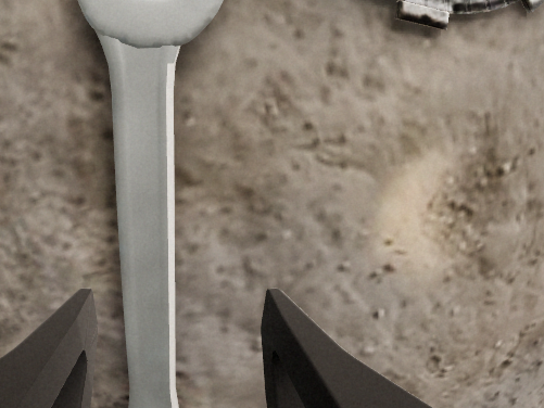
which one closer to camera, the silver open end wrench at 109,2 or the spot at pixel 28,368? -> The spot at pixel 28,368
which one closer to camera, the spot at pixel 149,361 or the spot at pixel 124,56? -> The spot at pixel 124,56
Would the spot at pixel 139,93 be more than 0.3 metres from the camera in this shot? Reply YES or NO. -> NO
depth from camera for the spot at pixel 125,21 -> Around 0.110 metres
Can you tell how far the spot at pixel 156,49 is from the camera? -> Around 0.115 metres
